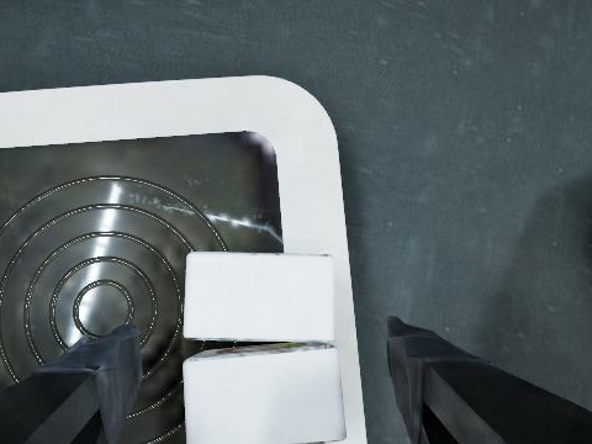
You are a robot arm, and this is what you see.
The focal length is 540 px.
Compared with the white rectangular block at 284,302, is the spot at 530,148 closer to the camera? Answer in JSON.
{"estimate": false}
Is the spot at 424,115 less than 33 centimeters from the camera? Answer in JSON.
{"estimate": true}
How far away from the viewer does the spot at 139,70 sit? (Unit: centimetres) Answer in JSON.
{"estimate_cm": 21.3}
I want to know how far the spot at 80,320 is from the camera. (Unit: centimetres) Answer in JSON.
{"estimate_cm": 16.2}
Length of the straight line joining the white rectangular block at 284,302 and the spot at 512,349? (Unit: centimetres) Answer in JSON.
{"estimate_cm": 11.4}
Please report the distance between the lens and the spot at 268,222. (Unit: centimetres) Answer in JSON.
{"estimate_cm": 17.1}
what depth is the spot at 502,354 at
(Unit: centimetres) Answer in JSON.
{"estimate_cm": 20.3}
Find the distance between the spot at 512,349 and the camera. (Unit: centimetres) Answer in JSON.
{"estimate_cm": 20.4}
